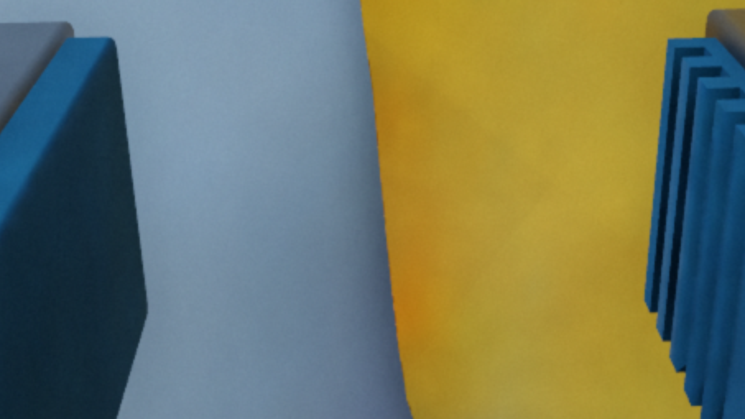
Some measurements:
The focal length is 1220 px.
Q: What is the forward (approach-axis) distance from the jaw tips to the spot at (543,234)?
A: 2.9cm
Q: How far does the spot at (543,234) sit to either side of the jaws?
A: 1.6cm right
